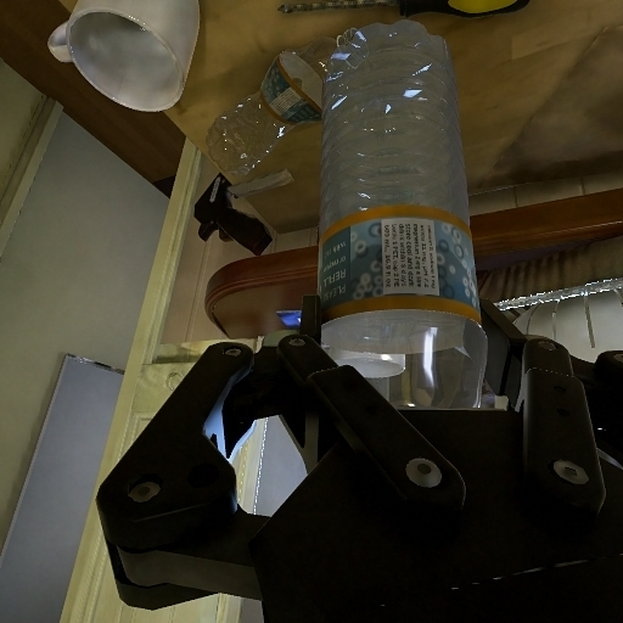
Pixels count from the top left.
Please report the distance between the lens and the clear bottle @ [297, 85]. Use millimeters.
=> 368 mm.
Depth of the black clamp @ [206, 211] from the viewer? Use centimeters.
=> 57.2 cm.
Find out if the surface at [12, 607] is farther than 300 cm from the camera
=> No.
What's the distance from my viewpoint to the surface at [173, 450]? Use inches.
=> 3.1 in.
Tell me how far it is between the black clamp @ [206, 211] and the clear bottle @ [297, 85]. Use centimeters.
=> 25.3 cm.
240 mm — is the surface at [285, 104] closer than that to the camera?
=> No.
